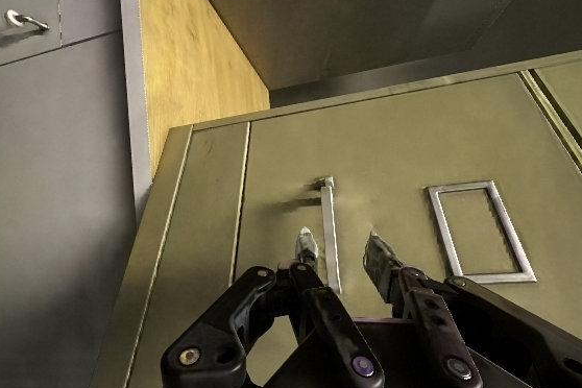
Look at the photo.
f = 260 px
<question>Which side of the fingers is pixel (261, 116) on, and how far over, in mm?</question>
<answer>left: 71 millimeters</answer>
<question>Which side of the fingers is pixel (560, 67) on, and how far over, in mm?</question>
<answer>right: 247 millimeters</answer>
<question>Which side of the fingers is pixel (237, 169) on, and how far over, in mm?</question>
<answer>left: 95 millimeters</answer>
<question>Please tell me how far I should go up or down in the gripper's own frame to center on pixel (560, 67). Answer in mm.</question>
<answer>up: 137 millimeters</answer>
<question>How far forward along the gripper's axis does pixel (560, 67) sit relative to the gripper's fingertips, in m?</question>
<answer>0.139 meters</answer>
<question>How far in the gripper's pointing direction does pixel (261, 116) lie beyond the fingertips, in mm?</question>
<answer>198 millimeters</answer>
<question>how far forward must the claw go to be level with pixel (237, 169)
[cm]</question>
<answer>14.4 centimeters</answer>
